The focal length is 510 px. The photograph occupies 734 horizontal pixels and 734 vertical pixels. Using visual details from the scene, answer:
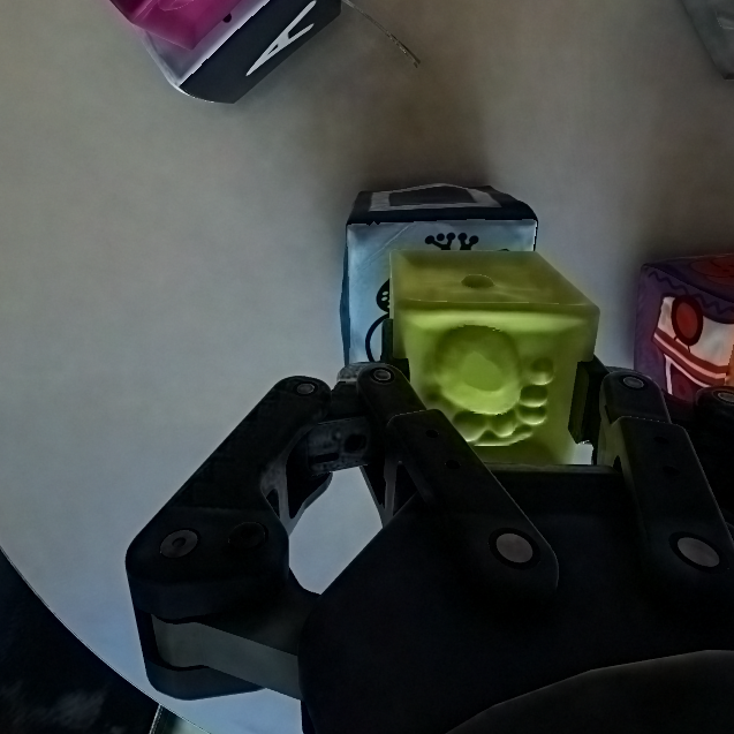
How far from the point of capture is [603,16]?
23.1 centimetres

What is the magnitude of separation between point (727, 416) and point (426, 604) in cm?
8.3

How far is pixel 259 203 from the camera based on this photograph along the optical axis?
279mm

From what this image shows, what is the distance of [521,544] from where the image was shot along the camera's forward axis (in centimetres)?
7.7

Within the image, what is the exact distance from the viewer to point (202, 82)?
185 millimetres

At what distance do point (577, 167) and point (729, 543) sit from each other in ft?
0.79

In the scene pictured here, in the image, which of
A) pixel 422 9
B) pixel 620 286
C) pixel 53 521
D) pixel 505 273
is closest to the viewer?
pixel 505 273

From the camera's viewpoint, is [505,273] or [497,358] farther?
[505,273]

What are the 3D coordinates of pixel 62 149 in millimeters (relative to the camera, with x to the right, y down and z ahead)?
(-173, -125, 266)

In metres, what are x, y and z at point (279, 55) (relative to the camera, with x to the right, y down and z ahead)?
(-0.043, -0.152, 0.223)

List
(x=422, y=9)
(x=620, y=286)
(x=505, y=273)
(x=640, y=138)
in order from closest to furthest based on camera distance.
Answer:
(x=505, y=273) < (x=422, y=9) < (x=640, y=138) < (x=620, y=286)

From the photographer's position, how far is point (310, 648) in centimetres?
7.3

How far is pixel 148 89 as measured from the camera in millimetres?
250

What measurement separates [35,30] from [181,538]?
0.29 meters

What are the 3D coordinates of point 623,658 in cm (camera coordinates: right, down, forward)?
(3.2, 3.5, 7.1)

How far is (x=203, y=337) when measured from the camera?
0.32 metres

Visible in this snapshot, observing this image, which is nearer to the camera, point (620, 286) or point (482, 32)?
point (482, 32)

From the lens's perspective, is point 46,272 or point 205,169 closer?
point 205,169

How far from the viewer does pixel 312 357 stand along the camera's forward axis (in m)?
0.33

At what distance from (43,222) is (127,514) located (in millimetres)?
219

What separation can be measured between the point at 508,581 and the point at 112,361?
0.32 m

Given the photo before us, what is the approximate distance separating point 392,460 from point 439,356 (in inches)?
1.75

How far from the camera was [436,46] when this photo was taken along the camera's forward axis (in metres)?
0.24
